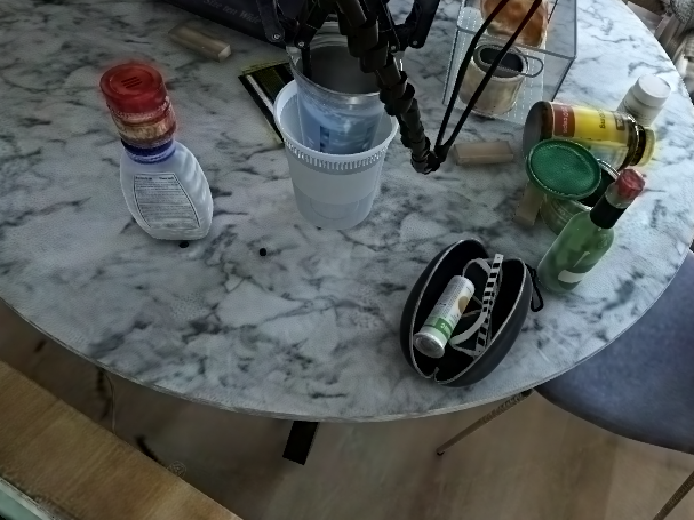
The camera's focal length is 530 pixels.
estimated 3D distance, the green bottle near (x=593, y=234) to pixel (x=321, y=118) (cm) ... 28
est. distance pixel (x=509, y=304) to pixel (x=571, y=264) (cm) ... 8
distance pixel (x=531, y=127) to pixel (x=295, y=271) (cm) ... 34
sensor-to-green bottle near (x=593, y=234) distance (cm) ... 48
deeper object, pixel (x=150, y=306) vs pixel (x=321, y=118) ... pixel (x=150, y=306)
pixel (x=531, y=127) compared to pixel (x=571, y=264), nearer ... pixel (x=571, y=264)
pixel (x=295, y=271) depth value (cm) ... 57
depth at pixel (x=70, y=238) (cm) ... 59
